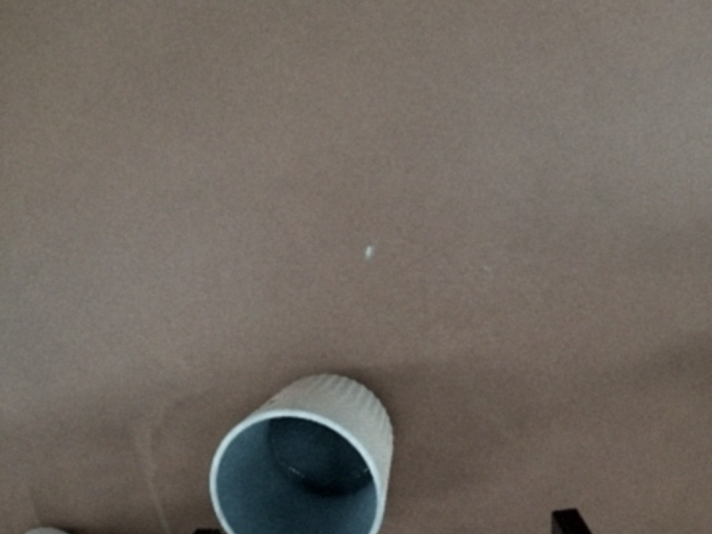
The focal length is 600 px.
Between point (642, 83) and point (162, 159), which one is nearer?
point (642, 83)

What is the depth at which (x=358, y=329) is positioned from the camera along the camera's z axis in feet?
1.110

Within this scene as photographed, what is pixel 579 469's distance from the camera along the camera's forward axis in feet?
1.058

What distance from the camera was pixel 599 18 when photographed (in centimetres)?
31.7

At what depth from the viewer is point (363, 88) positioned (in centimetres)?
33.6

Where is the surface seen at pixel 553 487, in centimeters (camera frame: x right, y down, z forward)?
(11.6, 13.1, 32.4)

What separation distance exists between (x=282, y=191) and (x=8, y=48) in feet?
0.806

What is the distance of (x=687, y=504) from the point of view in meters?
0.313

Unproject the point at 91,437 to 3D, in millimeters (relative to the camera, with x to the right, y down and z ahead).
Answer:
(-180, 109, 364)

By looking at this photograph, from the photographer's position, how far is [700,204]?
310 mm

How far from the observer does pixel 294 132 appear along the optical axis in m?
0.341

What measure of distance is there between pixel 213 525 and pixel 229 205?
7.90 inches

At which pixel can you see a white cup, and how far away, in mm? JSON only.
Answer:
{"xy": [313, 433], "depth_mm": 336}

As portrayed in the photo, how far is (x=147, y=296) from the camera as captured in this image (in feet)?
1.166

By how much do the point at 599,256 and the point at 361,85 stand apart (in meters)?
0.169

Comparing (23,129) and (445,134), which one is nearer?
(445,134)

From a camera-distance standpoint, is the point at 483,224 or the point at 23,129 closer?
the point at 483,224

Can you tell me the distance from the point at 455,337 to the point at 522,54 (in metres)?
0.169
